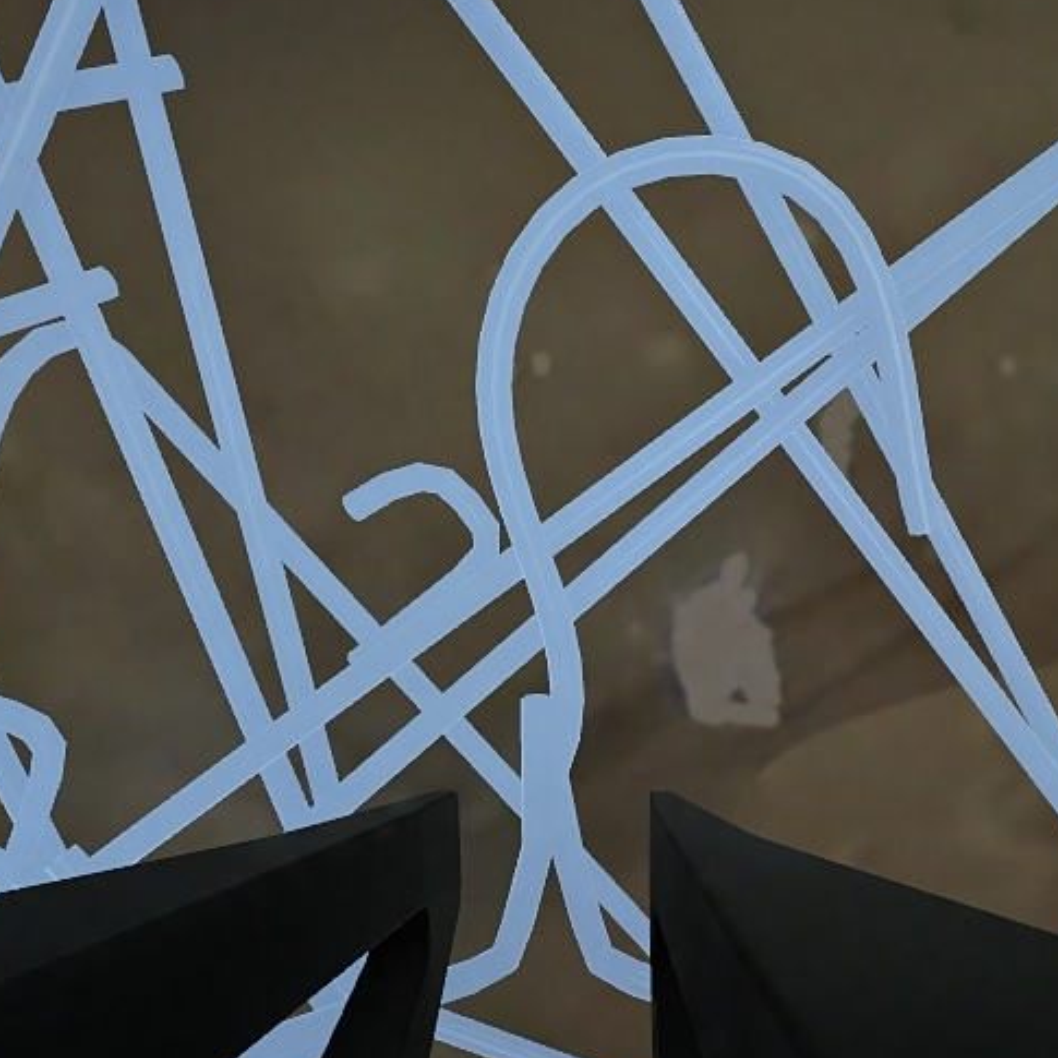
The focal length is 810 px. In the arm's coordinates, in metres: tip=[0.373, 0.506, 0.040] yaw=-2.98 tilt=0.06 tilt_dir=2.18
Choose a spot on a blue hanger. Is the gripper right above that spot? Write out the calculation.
Blue hanger: at (502, 315)
Where the gripper would land: (563, 775)
Error right in the image ~ -0.006 m
Error up in the image ~ 0.062 m
Image right, in the arm's axes = (cos(yaw), sin(yaw)) = (cos(-2.98), sin(-2.98)) = (-0.987, -0.161)
Image up, in the arm's axes = (-sin(yaw), cos(yaw)) = (0.161, -0.987)
Move = error right * image right + error up * image up = -0.006 * (-0.987, -0.161) + 0.062 * (0.161, -0.987) = (0.016, -0.060) m
Goal = tip + move = (0.373, 0.506) + (0.016, -0.060) = (0.389, 0.446) m
Distance to move = sqrt(0.016**2 + (-0.060)**2) = 0.062 m
Lined up (within 0.02 m)? 0.062 >= 0.02, so no
